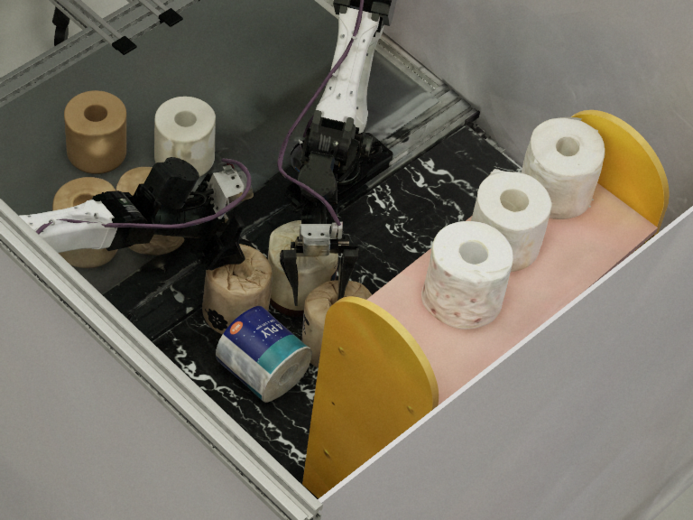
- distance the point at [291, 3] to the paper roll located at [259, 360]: 0.9 m
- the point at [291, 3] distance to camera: 3.6 m
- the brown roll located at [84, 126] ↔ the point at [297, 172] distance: 0.4 m
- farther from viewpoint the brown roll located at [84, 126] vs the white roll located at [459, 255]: The brown roll
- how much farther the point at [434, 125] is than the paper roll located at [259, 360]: 0.5 m
